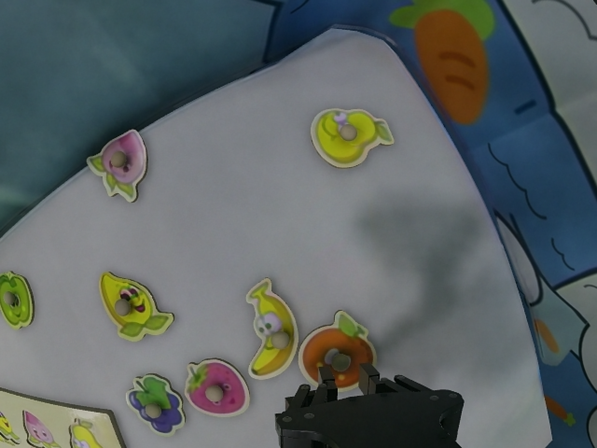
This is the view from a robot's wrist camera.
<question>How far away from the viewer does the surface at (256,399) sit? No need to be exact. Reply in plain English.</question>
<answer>In this image, the depth of the surface at (256,399) is roughly 8 inches.</answer>
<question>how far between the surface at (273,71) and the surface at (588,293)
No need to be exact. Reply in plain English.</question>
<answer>distance from the surface at (273,71) to the surface at (588,293) is roughly 13 inches</answer>
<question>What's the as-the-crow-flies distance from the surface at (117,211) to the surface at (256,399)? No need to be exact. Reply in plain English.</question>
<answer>A straight line from the surface at (117,211) to the surface at (256,399) would be 7 inches long.</answer>
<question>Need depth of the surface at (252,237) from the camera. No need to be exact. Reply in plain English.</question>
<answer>Relative to the camera, the surface at (252,237) sits at a depth of 8 inches.</answer>
